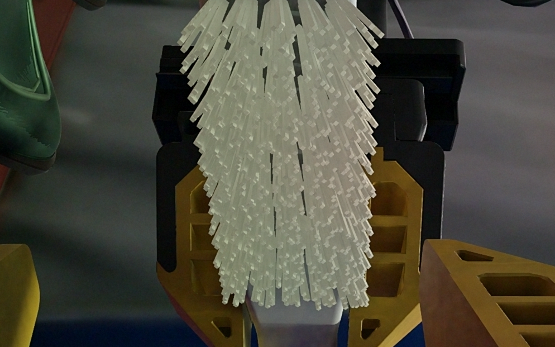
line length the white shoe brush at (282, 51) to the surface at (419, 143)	0.103 m.
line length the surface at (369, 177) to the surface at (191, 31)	0.104 m.
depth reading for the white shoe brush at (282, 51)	0.149 m.
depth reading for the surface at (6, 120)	0.388 m.
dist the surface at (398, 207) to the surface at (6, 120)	0.213 m.
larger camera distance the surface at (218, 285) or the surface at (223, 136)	The surface at (218, 285).
